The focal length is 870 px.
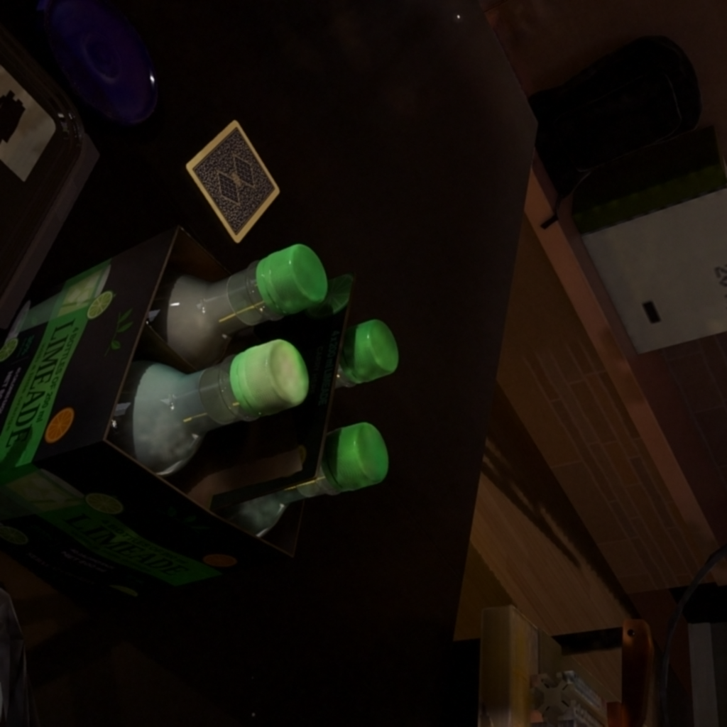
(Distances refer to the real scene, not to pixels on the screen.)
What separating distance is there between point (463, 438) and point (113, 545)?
50.3cm

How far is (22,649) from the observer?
166mm

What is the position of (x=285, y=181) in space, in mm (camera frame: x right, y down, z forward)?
(-61, -144, 683)

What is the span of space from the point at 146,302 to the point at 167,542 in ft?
0.335

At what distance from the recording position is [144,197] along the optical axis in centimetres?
53.4

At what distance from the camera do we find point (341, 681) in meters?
0.566

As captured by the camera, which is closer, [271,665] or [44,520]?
[44,520]

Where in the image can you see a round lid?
[102, 71]

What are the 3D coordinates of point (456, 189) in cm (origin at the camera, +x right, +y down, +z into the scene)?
(10.7, -20.1, 100.3)

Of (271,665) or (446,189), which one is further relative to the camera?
(446,189)

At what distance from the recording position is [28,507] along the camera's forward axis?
1.162ft

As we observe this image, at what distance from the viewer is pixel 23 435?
34.1 cm

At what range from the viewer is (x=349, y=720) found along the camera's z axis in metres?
0.561

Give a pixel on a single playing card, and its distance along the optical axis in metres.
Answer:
[242, 169], 0.631 metres

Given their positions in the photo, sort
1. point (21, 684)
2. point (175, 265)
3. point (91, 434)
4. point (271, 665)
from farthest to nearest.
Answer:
point (271, 665)
point (175, 265)
point (91, 434)
point (21, 684)

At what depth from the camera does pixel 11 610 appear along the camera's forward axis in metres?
0.154

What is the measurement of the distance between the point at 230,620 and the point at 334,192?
0.392 metres

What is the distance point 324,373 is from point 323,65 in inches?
20.97

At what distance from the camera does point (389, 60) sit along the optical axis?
940mm
